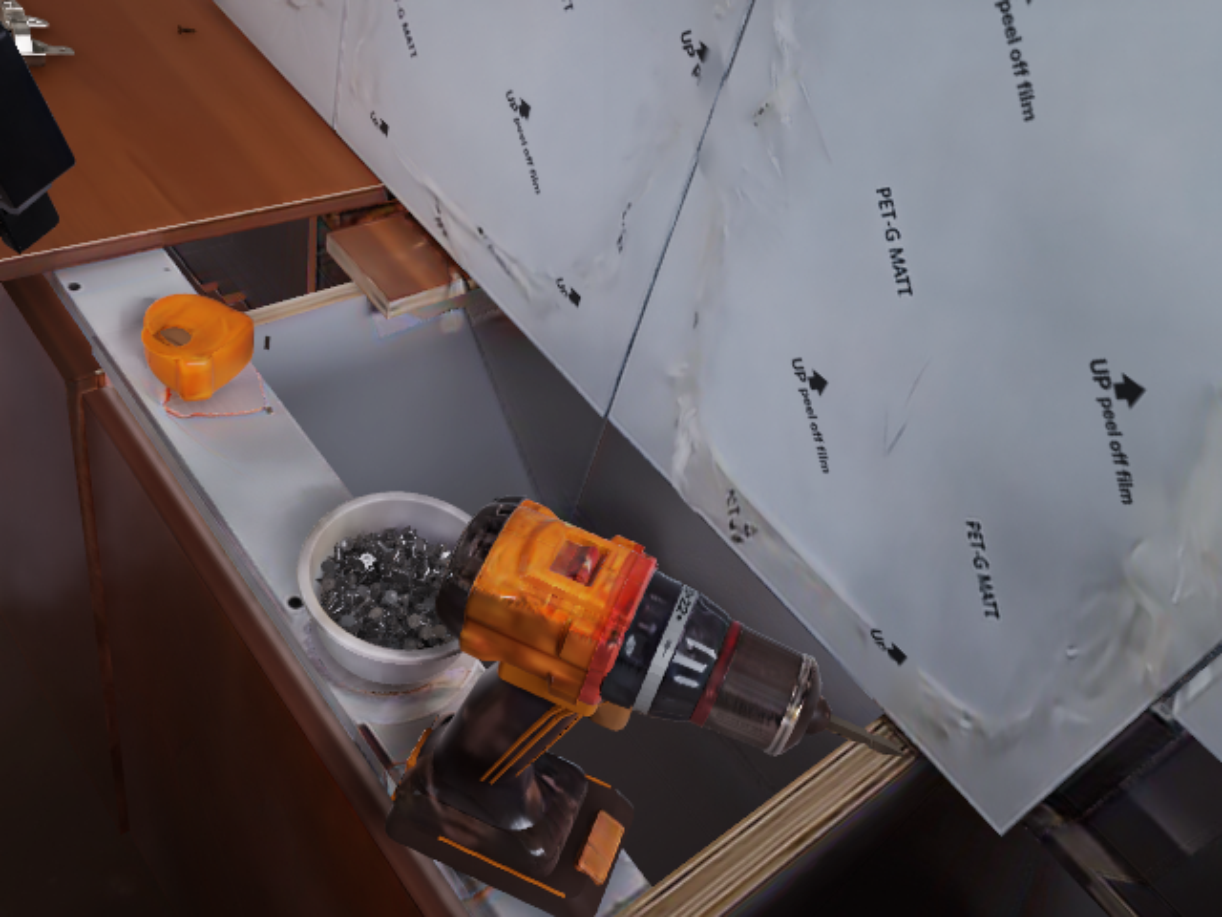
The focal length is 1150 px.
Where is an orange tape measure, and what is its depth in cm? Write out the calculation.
Position in the image: (193, 360)
Edge pixels: (145, 347), (253, 347)
Apparent span = 253 - 145 = 108 px
Physical span ≈ 7.3 cm
Distance = focal length · physical span / apparent span = 1150 · 7.3 / 108 = 77.7 cm
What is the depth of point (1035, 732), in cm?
61.8
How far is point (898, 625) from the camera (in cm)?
66.7
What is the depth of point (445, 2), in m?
0.792
